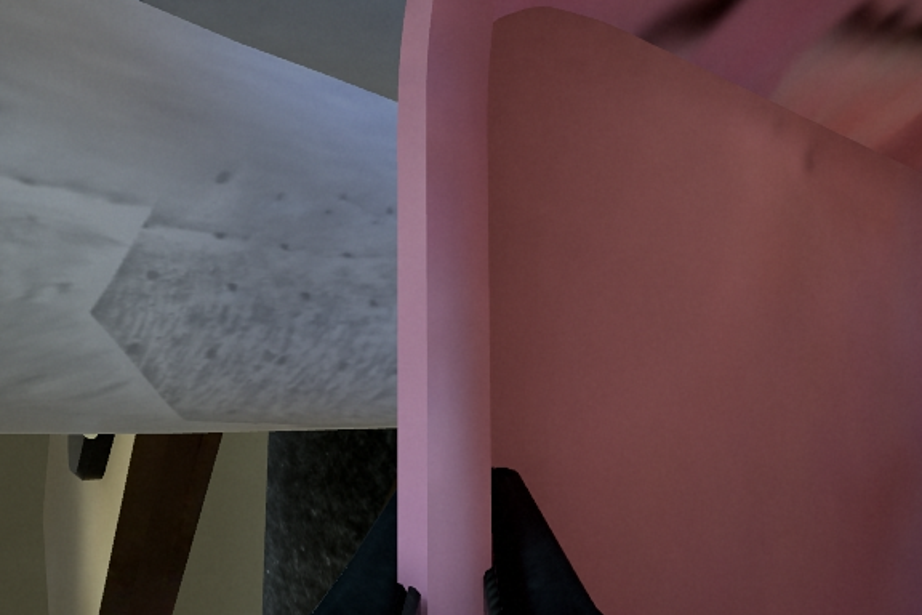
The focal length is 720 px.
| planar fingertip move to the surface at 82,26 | 14.1 cm to the left and 2.8 cm up |
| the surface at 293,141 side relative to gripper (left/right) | left |
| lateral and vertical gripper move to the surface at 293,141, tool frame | 7.7 cm to the left and 2.6 cm down |
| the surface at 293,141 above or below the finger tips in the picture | above |
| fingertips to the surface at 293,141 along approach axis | 25.6 cm |
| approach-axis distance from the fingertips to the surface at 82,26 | 22.6 cm |
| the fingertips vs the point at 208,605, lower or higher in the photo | higher |
